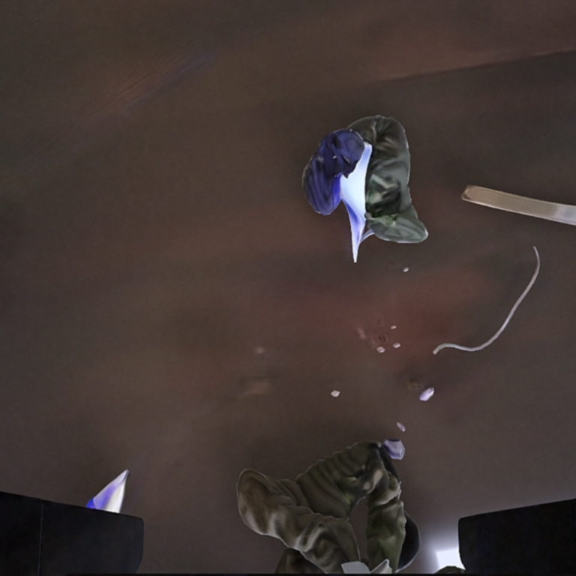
Prompt: Can you tell me how I should move the hand, sideways, vertically and forward or back, to get to the white thread, in millimeters?
Response: Shift 64 mm to the right, 50 mm up and 45 mm forward.

Prompt: What's the horizontal offset of the thin flat strip from the tool tip in this view, in millimeters?
Response: It's 70 mm to the right.

Prompt: In the gripper's own coordinates, how far up or down is the thin flat strip from its approach axis, in millimeters?
Response: I'd say 103 mm up.

Prompt: Calculate the end-effector-frame translation, excluding approach, that aligns the gripper with the surface at column 400, row 550. In millimeters, please.
Response: 35 mm to the right and 19 mm down, then it's aligned.

Prompt: how far forward must the claw go to be level with the thin flat strip
In millimeters, please.
Response: 36 mm.

Prompt: Robot, how far forward along the tool axis is the surface at column 393, row 211 from your fingertips, in millimeters?
Response: 28 mm along the approach axis.

Prompt: find the forward offset of the surface at column 345, row 139 from the fingertips along the gripper's axis
In millimeters, please.
Response: About 13 mm.

